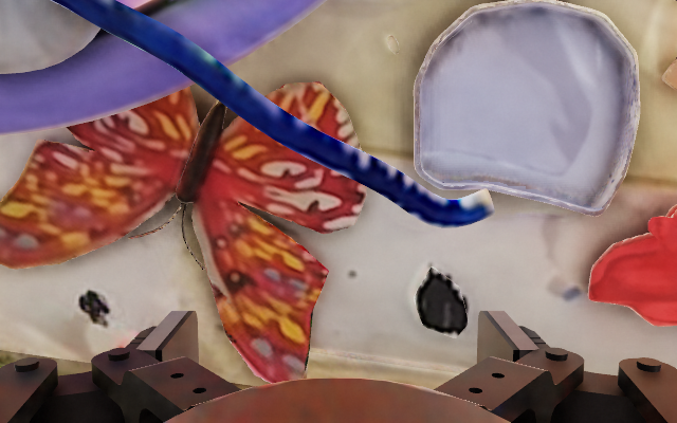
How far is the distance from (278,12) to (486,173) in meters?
0.130

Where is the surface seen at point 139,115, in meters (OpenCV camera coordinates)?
(-0.083, -0.040, 0.257)

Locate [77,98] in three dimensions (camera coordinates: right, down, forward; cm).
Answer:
(-6.8, -2.9, 16.0)

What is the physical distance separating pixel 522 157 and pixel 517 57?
0.040 metres

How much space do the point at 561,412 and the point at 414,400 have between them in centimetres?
9.0

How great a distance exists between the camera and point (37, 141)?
0.870ft

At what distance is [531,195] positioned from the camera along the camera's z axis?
0.793 ft

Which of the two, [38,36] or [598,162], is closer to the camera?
[38,36]

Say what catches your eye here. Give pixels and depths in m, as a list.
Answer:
- black chip [441,295]: 0.262 m
- lilac shell shaped lid [574,123]: 0.247 m
- red patterned butterfly [138,167]: 0.260 m

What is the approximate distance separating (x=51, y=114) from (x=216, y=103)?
0.305 feet

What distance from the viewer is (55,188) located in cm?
26.7

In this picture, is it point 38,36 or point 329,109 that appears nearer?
point 38,36

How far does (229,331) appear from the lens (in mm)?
271

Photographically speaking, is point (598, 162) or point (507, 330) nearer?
point (507, 330)

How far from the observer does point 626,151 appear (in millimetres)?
238

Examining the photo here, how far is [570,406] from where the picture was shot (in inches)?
5.36

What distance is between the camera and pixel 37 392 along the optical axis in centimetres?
12.4

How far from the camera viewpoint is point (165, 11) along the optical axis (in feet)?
0.504
